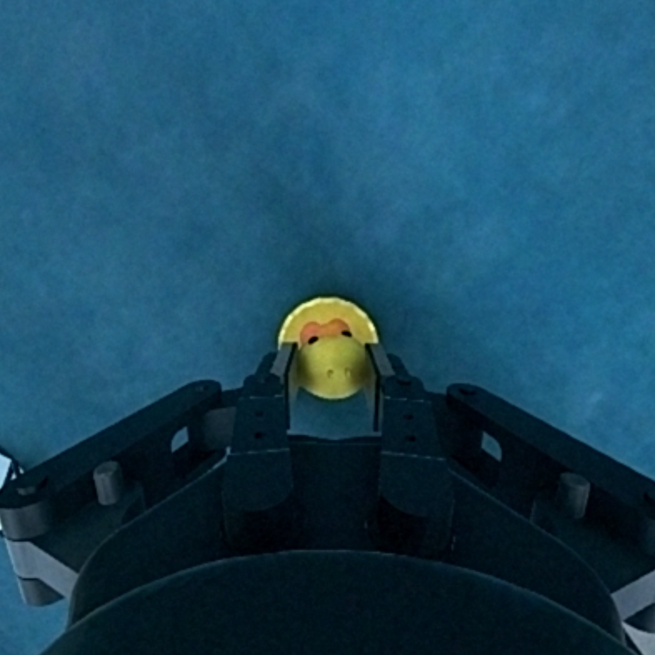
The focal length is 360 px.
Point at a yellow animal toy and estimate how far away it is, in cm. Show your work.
Position in the image: (332, 344)
Endpoints: (331, 320), (331, 397)
Apparent span = 397 - 320 = 77 px
Physical span ≈ 3.3 cm
Depth = focal length · physical span / apparent span = 360 · 3.3 / 77 = 15.4 cm
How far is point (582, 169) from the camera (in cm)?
16.2
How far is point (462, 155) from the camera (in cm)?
16.3
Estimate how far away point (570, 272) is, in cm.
17.5
